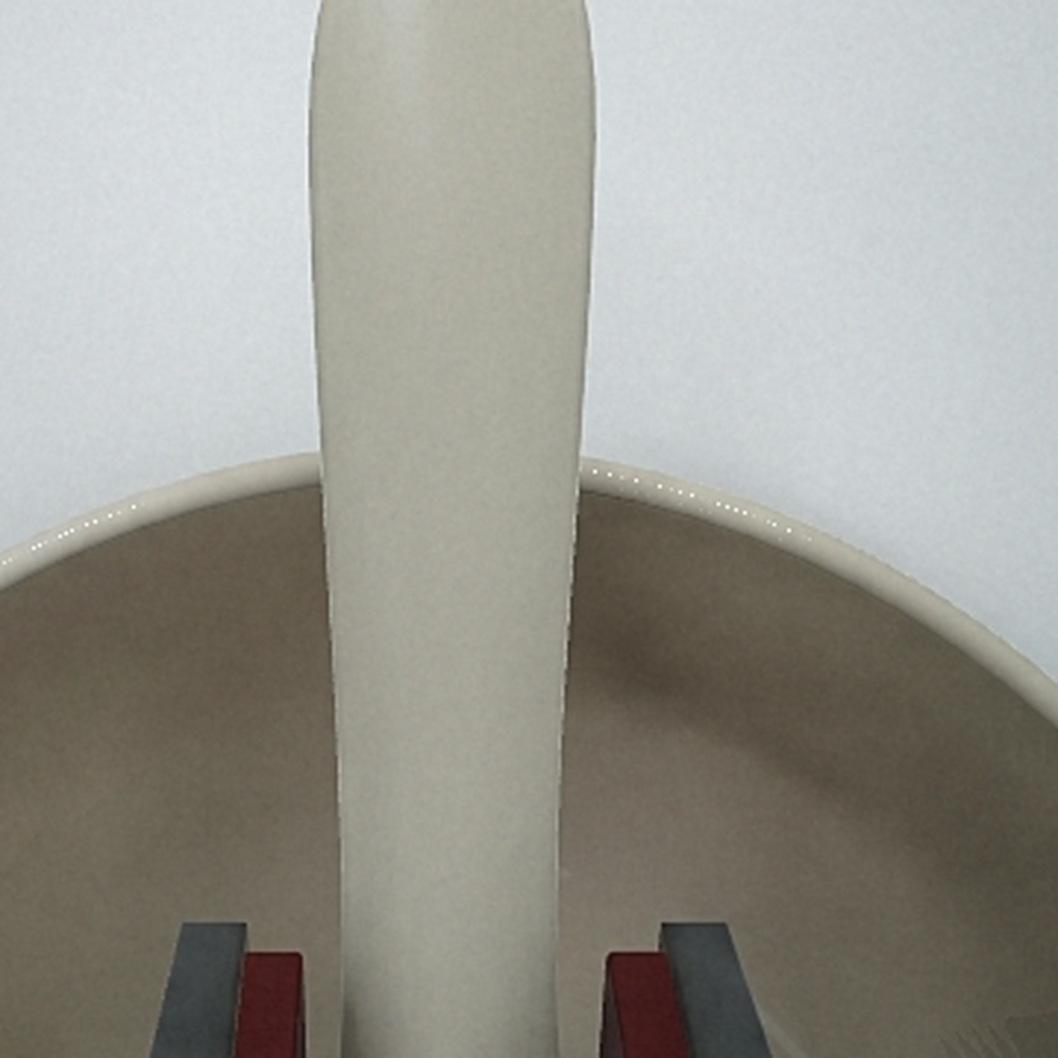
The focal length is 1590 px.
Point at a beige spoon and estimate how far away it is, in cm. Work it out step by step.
Pixel: (430, 251)
Endpoints: (329, 587), (570, 587)
Size in pixels = 570 - 329 = 241 px
Real size ~ 1.3 cm
Depth = focal length * real size / size in pixels = 1590 * 1.3 / 241 = 8.6 cm
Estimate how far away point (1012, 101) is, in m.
0.214
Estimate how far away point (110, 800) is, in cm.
16.9
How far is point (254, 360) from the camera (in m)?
0.205
